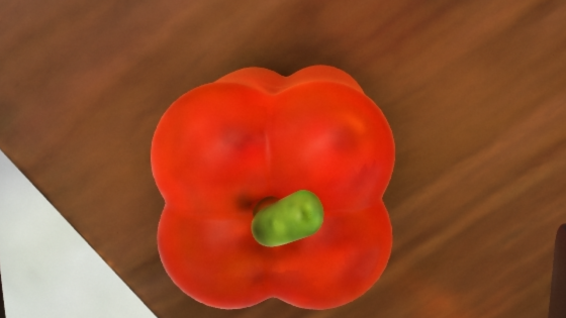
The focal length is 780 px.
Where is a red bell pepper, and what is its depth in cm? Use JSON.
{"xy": [304, 188], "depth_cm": 13.5}
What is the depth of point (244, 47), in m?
0.187
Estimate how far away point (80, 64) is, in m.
0.187
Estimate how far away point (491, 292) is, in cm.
20.5
